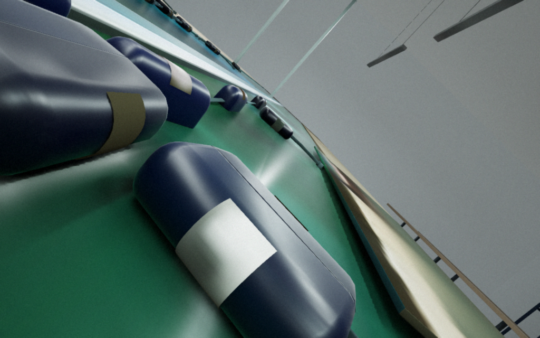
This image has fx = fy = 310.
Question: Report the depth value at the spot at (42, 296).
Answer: 62 mm

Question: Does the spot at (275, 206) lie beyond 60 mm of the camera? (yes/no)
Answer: Yes

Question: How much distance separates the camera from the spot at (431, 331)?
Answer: 201 mm

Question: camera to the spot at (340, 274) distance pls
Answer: 116 mm

